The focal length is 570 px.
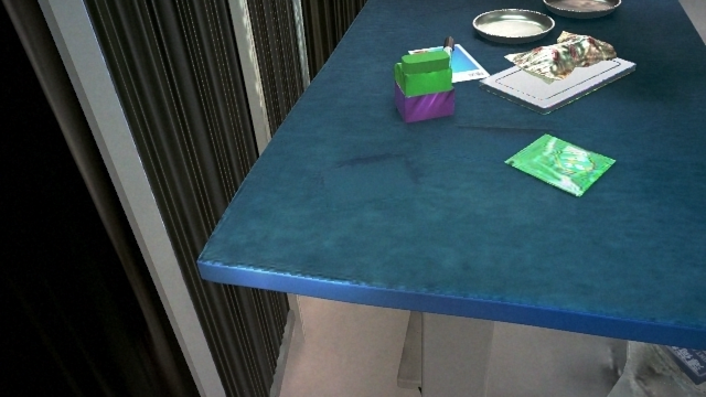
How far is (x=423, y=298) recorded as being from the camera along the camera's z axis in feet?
1.699

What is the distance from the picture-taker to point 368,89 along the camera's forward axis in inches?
33.56

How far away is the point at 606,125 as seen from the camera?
725 millimetres

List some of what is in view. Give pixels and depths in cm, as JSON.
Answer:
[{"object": "purple box", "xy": [445, 103], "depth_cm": 75.7}, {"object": "plate", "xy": [506, 23], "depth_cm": 102.8}, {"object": "green packet", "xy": [578, 172], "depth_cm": 63.8}, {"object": "green toy block", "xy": [426, 78], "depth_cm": 72.9}, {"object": "snack bag", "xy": [571, 55], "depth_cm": 80.0}]

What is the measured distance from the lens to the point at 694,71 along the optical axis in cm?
83.1

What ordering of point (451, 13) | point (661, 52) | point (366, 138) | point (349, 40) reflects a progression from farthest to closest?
point (451, 13) > point (349, 40) > point (661, 52) > point (366, 138)

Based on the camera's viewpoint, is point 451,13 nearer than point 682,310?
No

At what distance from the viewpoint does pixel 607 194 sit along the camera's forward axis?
61.0cm

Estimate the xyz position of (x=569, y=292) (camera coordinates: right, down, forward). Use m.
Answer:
(0.189, 0.082, 0.500)

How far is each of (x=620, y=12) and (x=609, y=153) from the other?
0.502m

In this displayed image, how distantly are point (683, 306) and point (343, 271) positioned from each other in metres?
0.292

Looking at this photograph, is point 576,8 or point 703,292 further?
point 576,8

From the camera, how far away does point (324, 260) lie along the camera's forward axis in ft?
1.821

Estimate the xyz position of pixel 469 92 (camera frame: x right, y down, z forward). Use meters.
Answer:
(0.167, -0.153, 0.825)

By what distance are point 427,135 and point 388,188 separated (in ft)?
0.411

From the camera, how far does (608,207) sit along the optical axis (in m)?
0.591

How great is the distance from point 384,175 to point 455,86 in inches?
9.88

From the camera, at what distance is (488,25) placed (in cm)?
102.5
